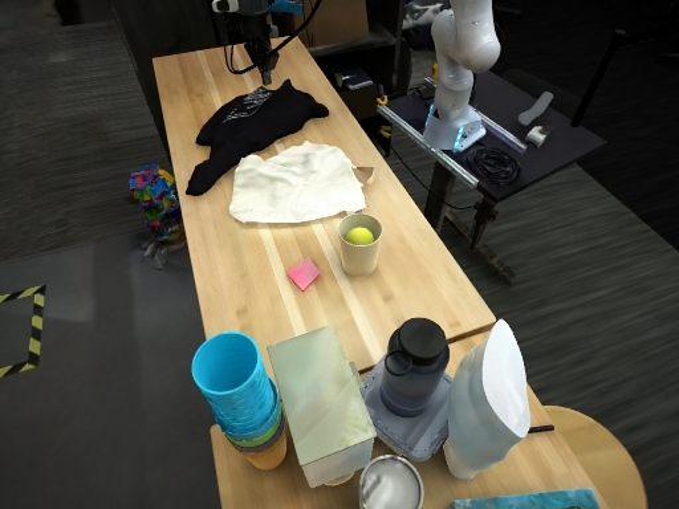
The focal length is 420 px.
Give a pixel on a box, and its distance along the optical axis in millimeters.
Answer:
[361,453], 600 millimeters

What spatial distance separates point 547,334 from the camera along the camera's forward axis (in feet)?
6.635

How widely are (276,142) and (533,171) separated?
0.839 m

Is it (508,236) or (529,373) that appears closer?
(529,373)

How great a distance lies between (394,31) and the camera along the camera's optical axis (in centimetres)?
231.7

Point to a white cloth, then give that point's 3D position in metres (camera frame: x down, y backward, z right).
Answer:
(314, 188), at (-0.180, -1.155, -0.067)

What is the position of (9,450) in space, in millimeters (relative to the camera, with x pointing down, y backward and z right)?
(788, -1695, -1328)

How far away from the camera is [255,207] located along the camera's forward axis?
111.0cm

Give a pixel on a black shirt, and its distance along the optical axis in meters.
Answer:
(247, 133), 1.253 meters

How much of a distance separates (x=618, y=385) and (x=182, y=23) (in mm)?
2514

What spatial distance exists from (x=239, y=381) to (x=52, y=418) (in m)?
1.693

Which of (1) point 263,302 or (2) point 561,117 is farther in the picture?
(2) point 561,117

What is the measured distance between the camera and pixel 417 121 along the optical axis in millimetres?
1556

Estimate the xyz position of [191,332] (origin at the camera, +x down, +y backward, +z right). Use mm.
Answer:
(376, -2042, -718)

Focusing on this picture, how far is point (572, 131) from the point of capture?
59.38 inches

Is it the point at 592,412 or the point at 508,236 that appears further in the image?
the point at 508,236

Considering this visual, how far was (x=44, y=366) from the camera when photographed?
1.929m

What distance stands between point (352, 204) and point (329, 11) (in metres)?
1.541

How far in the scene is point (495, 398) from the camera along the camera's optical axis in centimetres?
51.8

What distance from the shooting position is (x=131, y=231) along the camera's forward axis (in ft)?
8.143
